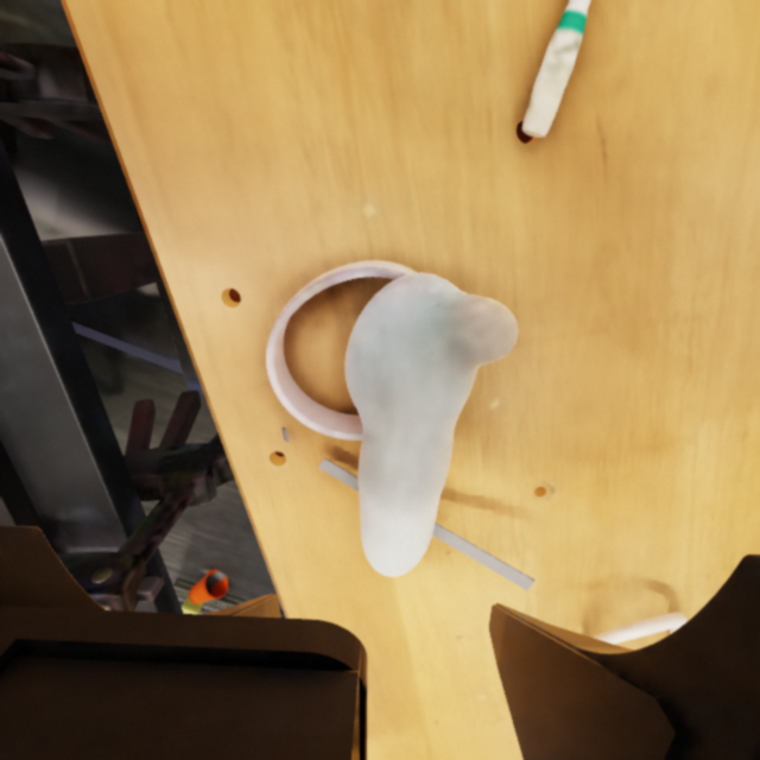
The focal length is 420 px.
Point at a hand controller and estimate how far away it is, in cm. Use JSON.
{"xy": [393, 352], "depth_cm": 14.4}
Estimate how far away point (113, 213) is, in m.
0.864
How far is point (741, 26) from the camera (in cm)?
13.9
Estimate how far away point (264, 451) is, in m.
0.206
